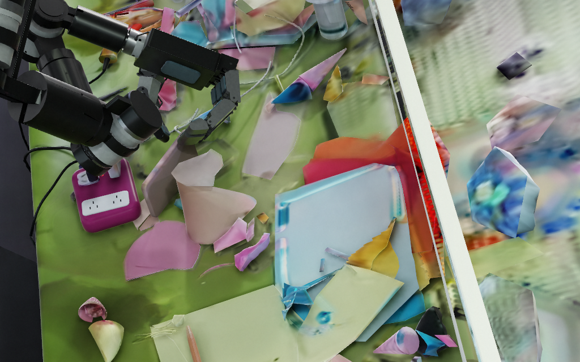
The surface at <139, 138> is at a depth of 11.9 feet.
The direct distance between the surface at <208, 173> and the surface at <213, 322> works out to 0.8 feet.
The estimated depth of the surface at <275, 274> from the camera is 12.0 feet.
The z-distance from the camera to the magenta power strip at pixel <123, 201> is 12.6 feet.
